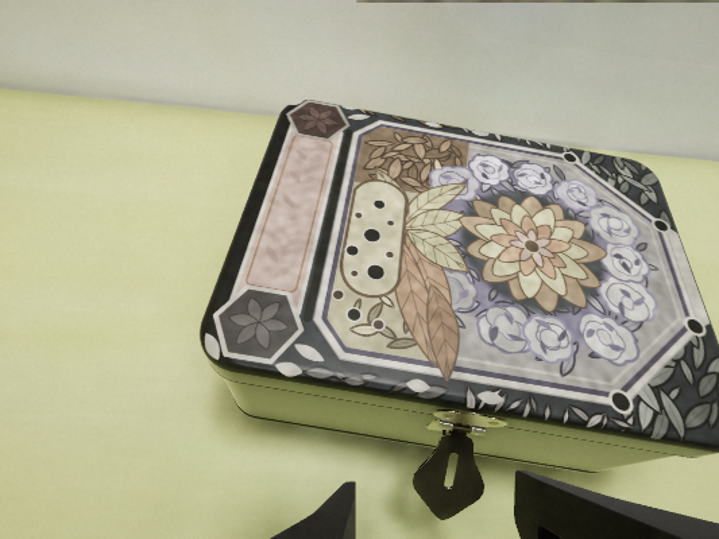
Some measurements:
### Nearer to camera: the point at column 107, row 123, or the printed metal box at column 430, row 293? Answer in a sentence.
Of the point at column 107, row 123 and the printed metal box at column 430, row 293, the one in front from the camera's view is the printed metal box at column 430, row 293.

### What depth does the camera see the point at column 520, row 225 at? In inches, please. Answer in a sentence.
The point at column 520, row 225 is at a depth of 6.3 inches.

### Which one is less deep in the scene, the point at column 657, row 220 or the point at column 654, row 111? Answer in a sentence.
Depth-wise, of the point at column 657, row 220 and the point at column 654, row 111, the nearer is the point at column 657, row 220.

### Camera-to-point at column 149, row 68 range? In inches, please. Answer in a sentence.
The distance from the camera to the point at column 149, row 68 is 10.0 inches.

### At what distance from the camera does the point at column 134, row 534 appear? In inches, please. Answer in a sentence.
In camera coordinates, the point at column 134, row 534 has a depth of 5.9 inches.

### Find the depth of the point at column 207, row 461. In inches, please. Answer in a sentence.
Looking through the camera, the point at column 207, row 461 is about 6.5 inches away.

